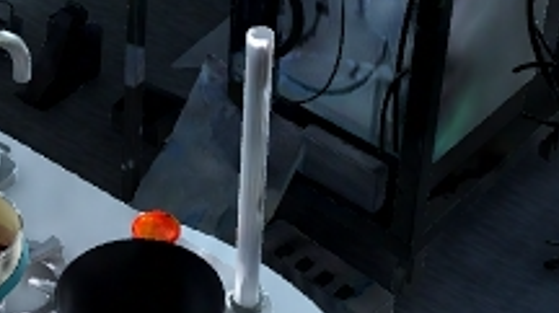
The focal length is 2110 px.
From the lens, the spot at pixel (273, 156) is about 3.90 m away.
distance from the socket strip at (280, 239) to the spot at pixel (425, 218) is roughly 0.29 m
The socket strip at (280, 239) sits 3.96 m from the camera.
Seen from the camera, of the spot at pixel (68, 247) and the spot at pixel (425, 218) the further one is the spot at pixel (425, 218).
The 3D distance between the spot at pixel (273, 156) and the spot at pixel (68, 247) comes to 1.65 m.
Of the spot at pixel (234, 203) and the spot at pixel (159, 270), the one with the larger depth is the spot at pixel (234, 203).
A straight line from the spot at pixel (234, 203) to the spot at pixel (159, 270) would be 1.79 m long.
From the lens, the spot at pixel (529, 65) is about 3.89 m away.
